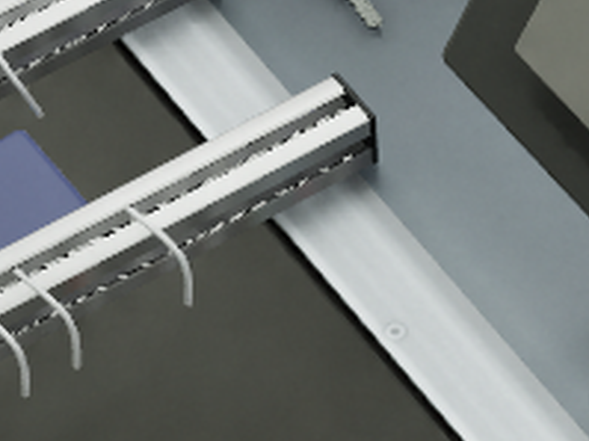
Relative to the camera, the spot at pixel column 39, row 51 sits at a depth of ten feet.
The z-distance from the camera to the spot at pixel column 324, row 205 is ten feet.
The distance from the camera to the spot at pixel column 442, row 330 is nine feet.
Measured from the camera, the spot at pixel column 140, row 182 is nine feet away.
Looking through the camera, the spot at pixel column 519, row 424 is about nine feet away.
